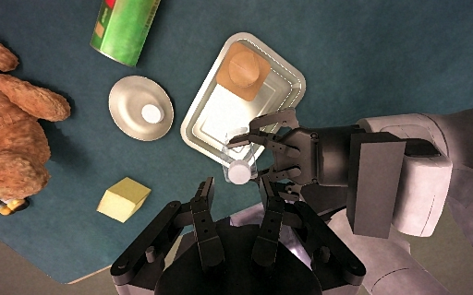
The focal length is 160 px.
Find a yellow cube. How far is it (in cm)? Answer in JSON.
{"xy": [131, 194], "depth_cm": 36.0}
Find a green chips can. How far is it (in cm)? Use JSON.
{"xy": [112, 24], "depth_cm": 23.5}
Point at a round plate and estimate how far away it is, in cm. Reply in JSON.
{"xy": [125, 117], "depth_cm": 34.1}
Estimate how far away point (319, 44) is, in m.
0.298
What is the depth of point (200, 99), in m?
0.315
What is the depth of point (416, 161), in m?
0.106
